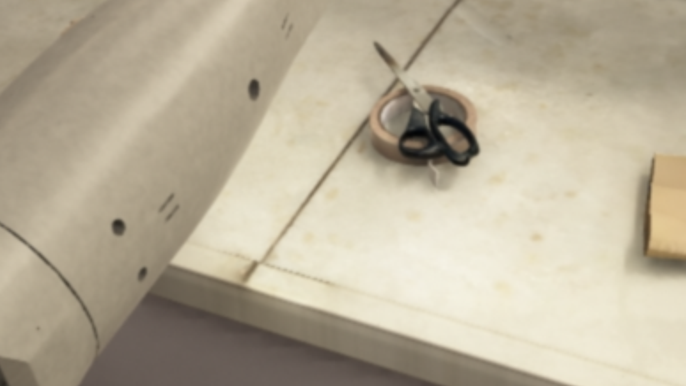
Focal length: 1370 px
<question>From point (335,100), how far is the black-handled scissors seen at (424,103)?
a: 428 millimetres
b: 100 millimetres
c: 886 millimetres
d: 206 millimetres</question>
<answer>b</answer>
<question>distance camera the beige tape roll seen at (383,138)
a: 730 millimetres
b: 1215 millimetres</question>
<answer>b</answer>
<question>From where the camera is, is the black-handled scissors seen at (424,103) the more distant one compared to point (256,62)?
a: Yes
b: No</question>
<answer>a</answer>
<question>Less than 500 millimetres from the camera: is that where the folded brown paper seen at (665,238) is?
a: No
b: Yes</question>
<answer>a</answer>
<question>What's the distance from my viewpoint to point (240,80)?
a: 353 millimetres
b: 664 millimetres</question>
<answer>b</answer>
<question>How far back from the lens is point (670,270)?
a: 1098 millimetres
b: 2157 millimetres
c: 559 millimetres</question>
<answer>a</answer>
